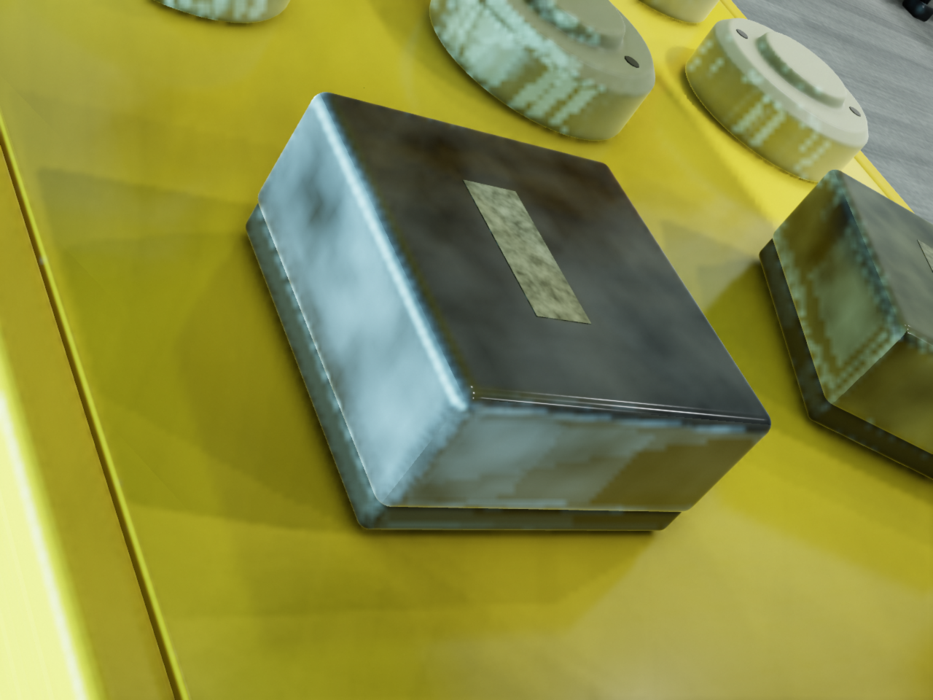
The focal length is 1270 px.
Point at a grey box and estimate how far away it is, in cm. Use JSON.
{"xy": [434, 286], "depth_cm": 27.0}
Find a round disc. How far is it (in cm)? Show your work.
Location: (814, 110)
Opposite edges: (703, 38), (852, 158)
Apparent size = √((852 − 703)² + (158 − 38)²) = 191 px
Real size ≈ 8.9 cm
Distance from the camera = focal length × real size / apparent size = 1270 × 8.9 / 191 = 59.2 cm
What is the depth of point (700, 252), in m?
0.475
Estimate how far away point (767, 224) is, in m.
0.531
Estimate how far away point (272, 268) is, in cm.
31.5
